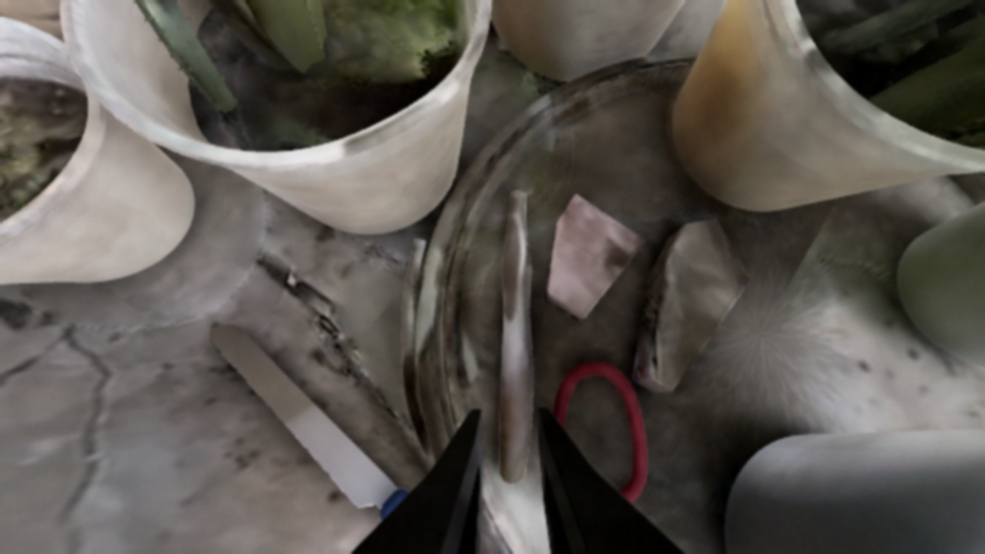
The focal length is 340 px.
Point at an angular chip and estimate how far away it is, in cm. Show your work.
Pixel: (693, 257)
Edge pixels: (632, 374), (725, 235)
Span in pixels = sqrt((725 - 632)**2 + (374 - 235)**2) = 167 px
True span ~ 6.6 cm
Depth = focal length * true span / span in pixels = 340 * 6.6 / 167 = 13.4 cm
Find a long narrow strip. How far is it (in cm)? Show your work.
Pixel: (516, 260)
Edge pixels: (514, 482), (520, 190)
Span in pixels = sqrt((520 - 514)**2 + (482 - 190)**2) = 292 px
True span ~ 11.1 cm
Depth = focal length * true span / span in pixels = 340 * 11.1 / 292 = 12.9 cm
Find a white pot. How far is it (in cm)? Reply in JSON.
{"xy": [302, 51], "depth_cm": 11.7}
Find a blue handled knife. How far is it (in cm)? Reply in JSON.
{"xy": [354, 463], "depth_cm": 13.6}
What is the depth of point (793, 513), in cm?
9.6
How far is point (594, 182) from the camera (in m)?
0.15
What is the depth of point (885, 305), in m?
0.14
